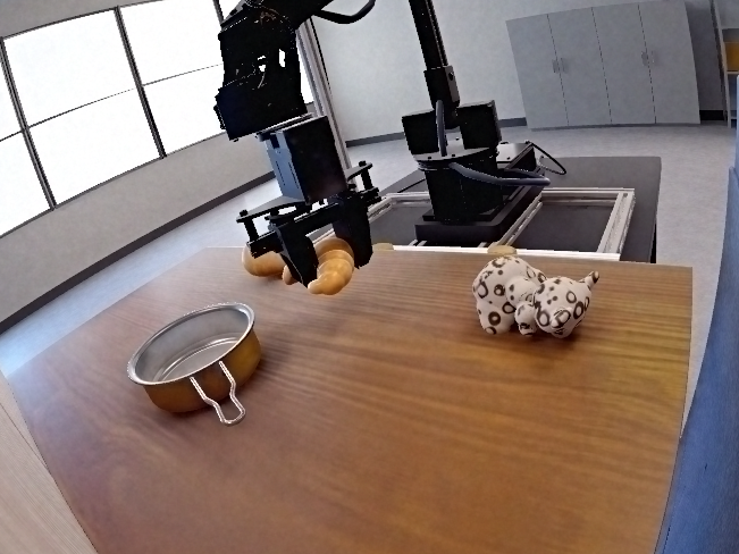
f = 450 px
Operator: Guess how far the white leopard spotted toy at pixel (555,311) is from the lens. No need to be exact. Don't use digits.
Robot: twenty-two centimetres
Operator: Is the point at (450,231) or the small saucepan at pixel (196,371) the nearer one?
Robot: the small saucepan at pixel (196,371)
Operator: How much more distant from the viewpoint is the point at (386,202) than the croissant at pixel (334,260)? No need to be exact. Don't use digits.
Robot: forty-five centimetres
Operator: Does the point at (534,299) sit beyond the 10 centimetres mark from the camera?
Robot: yes
Operator: Where along the depth axis is the point at (273,253), counting from the camera? No need to be exact. Don't use digits.
Robot: forty-two centimetres
Operator: Okay, the point at (137,517) versus the point at (698,280): which one's closer to the camera?
Robot: the point at (137,517)
Operator: What's the distance to the point at (543,167) from the camera position? No need to be exact. Don't use digits.
Robot: seventy-five centimetres
